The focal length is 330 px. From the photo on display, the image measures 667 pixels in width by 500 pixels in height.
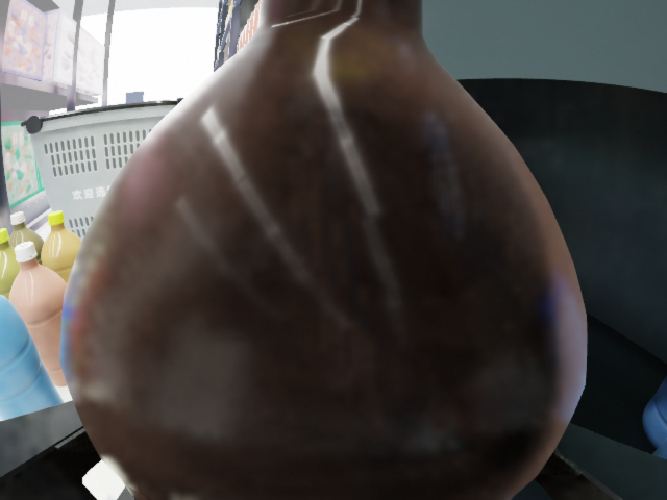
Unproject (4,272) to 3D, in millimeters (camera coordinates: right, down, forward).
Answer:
(-503, 34, 314)

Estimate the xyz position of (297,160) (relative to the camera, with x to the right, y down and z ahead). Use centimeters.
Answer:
(-0.3, -0.7, 2.4)

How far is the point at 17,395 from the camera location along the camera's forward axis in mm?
167

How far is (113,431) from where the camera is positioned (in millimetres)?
23

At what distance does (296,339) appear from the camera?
0.069ft

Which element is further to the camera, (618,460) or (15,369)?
(15,369)

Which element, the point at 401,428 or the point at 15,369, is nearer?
the point at 401,428

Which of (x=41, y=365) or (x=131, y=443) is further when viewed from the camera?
(x=41, y=365)

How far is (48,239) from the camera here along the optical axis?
1.313 ft

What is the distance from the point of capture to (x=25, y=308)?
0.27m

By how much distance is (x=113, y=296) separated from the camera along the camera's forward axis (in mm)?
24

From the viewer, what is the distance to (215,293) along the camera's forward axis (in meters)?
0.02

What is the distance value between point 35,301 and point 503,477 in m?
0.46

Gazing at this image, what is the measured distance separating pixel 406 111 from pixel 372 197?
0.01m

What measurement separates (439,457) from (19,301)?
0.47 m

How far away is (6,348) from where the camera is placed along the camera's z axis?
0.16 meters

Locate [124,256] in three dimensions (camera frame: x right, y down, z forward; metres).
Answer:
(-0.018, 0.001, 0.024)

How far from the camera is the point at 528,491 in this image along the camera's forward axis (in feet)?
0.52

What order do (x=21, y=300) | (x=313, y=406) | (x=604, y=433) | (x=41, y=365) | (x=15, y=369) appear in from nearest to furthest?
(x=313, y=406)
(x=15, y=369)
(x=604, y=433)
(x=41, y=365)
(x=21, y=300)

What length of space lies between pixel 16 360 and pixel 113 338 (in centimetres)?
30.4

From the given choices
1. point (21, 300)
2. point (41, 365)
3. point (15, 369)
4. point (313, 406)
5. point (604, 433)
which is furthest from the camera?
point (21, 300)

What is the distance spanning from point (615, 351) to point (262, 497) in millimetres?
479

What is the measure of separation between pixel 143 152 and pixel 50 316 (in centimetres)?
43.8
